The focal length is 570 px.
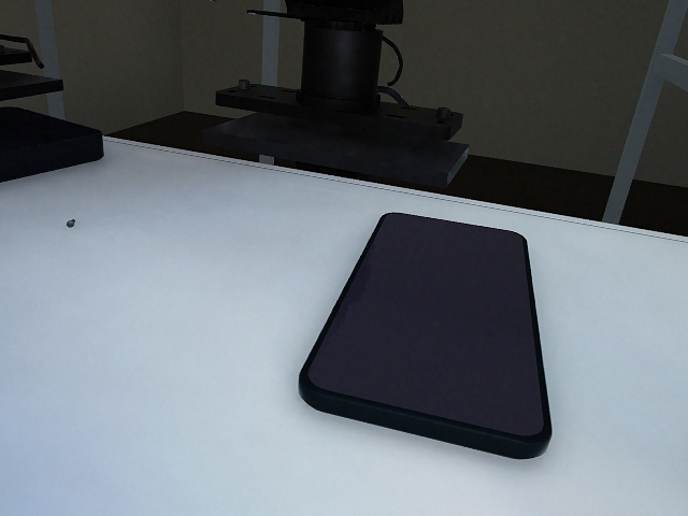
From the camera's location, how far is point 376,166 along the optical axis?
442 millimetres

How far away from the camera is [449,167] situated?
0.440 m

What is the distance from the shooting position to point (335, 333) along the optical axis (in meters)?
0.200

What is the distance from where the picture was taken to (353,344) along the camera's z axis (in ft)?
0.640

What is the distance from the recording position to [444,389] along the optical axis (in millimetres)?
178

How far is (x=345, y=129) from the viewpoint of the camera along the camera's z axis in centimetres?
52.9

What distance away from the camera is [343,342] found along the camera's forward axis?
0.196 metres

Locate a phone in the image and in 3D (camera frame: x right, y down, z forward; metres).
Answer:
(442, 283), at (0.041, 0.011, 0.243)

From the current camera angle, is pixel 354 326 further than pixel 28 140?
No

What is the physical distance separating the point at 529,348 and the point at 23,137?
38.4cm

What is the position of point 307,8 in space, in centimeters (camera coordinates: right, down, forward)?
(-2.7, -19.1, 43.7)

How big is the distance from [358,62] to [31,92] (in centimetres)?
38.7

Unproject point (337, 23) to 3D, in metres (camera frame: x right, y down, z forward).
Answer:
(-0.005, -0.175, 0.428)

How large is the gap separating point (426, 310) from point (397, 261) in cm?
4.2

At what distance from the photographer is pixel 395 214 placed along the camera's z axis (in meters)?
0.313

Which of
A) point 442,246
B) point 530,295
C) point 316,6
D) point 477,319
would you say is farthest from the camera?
point 316,6

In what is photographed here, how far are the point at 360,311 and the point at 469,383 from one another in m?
0.051

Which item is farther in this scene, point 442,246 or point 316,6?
point 316,6
